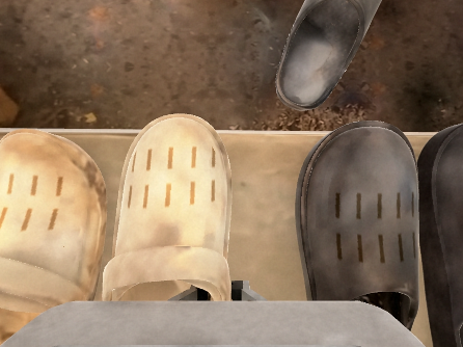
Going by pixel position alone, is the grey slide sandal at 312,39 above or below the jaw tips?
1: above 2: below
1

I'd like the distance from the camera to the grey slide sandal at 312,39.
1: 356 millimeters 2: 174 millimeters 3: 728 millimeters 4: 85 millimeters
1

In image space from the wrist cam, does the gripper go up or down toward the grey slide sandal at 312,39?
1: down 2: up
2

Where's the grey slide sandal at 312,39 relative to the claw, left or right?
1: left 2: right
2

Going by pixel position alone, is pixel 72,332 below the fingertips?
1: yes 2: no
1

